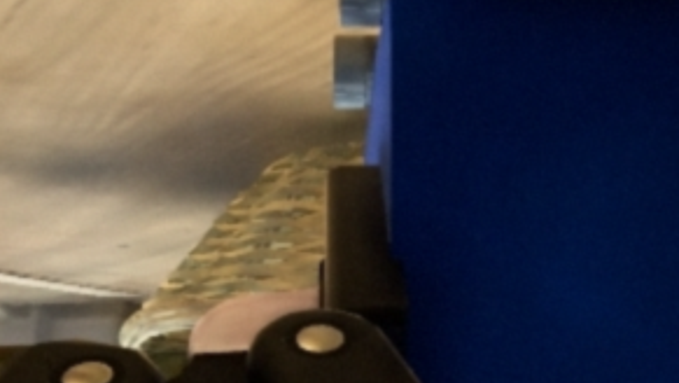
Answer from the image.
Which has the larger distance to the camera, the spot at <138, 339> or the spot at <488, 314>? spot at <138, 339>
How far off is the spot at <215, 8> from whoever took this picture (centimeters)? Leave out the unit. 25.9
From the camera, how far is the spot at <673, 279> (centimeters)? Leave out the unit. 13.6
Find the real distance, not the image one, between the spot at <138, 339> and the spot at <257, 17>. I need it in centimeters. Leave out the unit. 11.9
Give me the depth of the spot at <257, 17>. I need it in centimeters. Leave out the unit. 26.4
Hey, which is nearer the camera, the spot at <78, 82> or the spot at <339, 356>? spot at <339, 356>
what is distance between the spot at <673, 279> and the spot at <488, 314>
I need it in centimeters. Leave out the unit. 1.8
